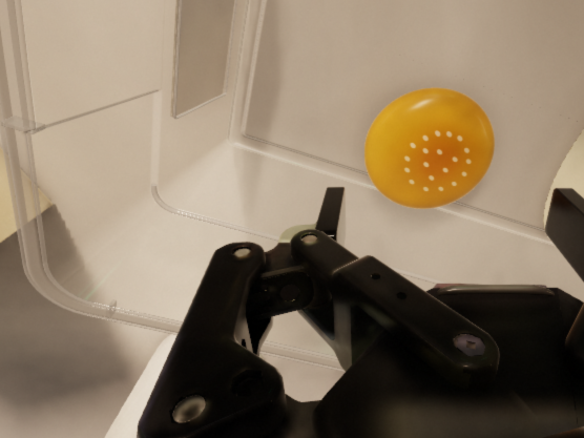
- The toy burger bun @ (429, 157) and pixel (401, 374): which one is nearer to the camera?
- Pixel (401, 374).
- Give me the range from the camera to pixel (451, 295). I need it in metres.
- Roughly 0.089 metres.
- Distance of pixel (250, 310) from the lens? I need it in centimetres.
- Roughly 11.5 centimetres.
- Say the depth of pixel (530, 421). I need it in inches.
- Roughly 2.3 inches.
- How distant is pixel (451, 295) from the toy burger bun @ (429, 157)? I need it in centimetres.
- Roughly 11.7 centimetres.
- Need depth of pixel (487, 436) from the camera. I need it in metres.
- Roughly 0.059 metres.
